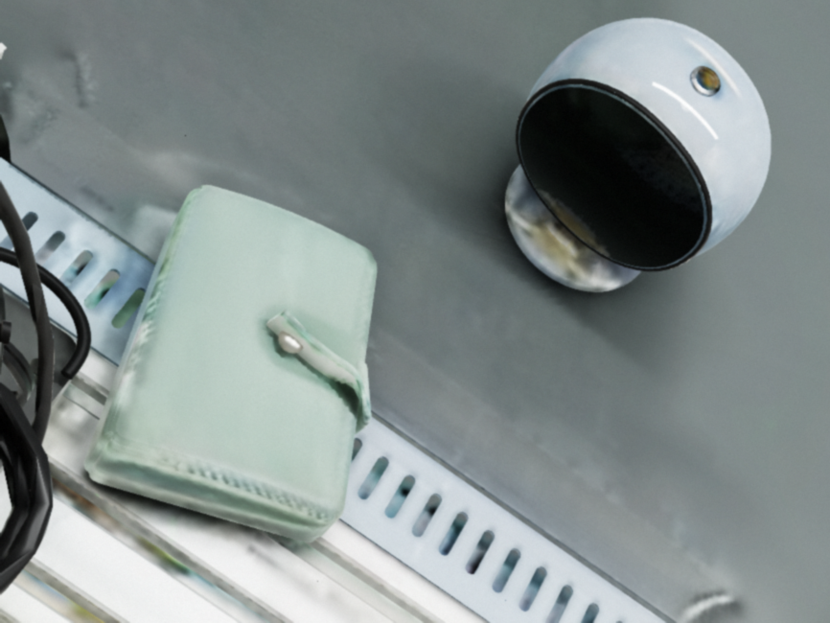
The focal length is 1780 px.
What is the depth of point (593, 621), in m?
0.606
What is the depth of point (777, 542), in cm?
65.0
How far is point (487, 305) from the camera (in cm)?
64.8
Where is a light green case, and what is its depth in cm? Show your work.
Location: (248, 334)
Edges: (205, 513), (294, 213)
Size in pixels = √((294 - 205)² + (513 - 213)²) = 313 px
Real size ≈ 10.3 cm
Depth = focal length · real size / size in pixels = 1780 · 10.3 / 313 = 58.6 cm
